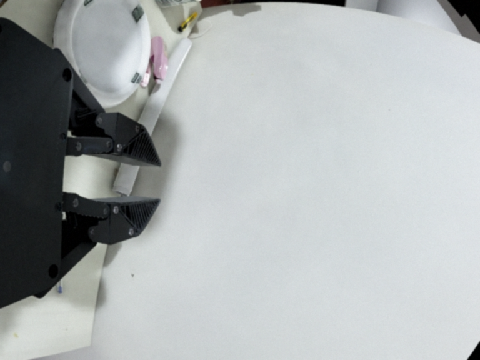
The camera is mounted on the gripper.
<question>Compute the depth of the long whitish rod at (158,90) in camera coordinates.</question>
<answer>Approximately 464 mm</answer>
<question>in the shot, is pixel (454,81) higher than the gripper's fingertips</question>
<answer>Yes</answer>
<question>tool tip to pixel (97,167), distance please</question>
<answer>Approximately 230 mm</answer>
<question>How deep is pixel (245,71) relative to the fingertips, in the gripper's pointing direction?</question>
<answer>Approximately 305 mm</answer>
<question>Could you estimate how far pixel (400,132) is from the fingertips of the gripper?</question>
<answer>Approximately 425 mm</answer>
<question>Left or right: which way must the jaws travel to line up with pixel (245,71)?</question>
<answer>Right</answer>
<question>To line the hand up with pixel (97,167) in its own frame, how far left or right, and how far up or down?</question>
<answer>171 mm to the left, 30 mm up</answer>
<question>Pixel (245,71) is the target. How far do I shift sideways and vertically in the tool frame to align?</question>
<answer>69 mm to the right, 257 mm up</answer>
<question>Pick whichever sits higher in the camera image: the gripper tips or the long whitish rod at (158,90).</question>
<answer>The long whitish rod at (158,90)</answer>
